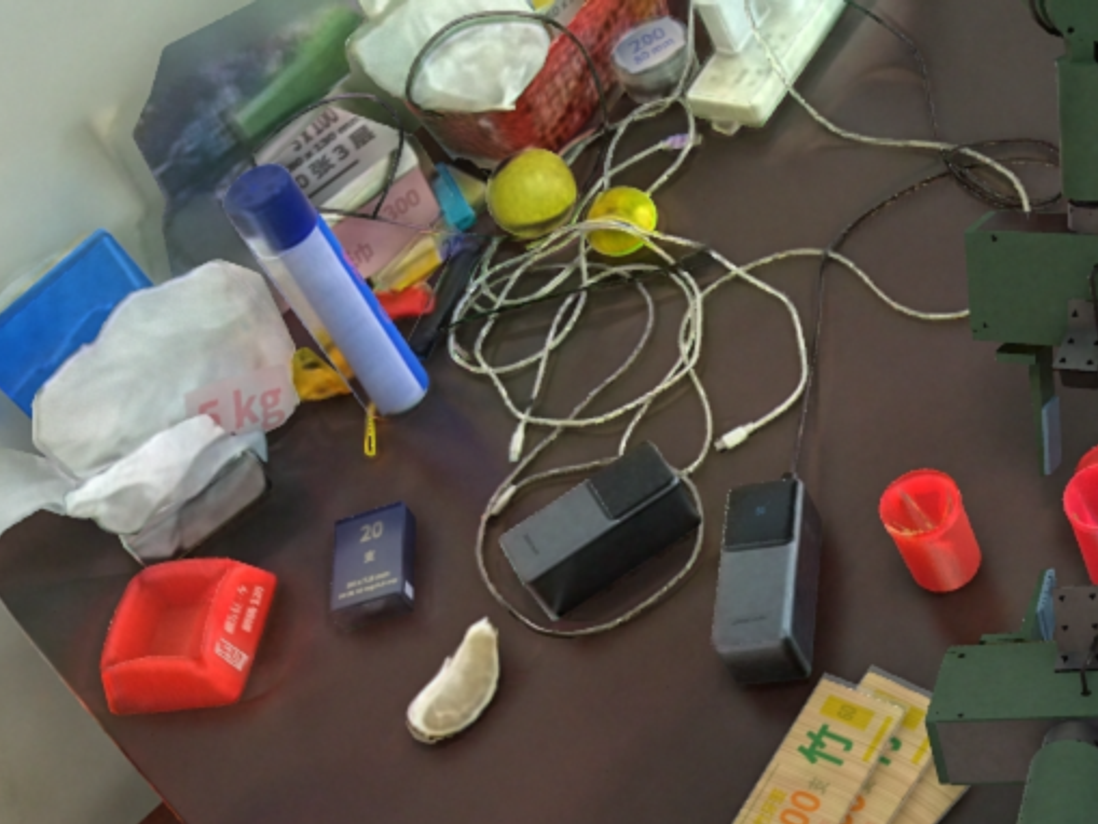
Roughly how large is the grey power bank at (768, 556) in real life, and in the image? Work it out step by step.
Actual span ≈ 13.4 cm
Endpoints: (759, 683), (774, 481)
Span in the image = √((774 - 759)² + (683 - 481)²) = 203 px
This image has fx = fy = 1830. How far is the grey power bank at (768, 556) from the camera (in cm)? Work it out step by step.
Distance from the camera = focal length × actual span / span in the image = 1830 × 13.4 / 203 = 120.8 cm
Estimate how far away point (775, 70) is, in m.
1.476
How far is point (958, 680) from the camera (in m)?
0.984
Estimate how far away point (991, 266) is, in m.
1.100
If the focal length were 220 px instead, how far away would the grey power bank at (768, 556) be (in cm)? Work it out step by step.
Distance from the camera = focal length × actual span / span in the image = 220 × 13.4 / 203 = 14.5 cm
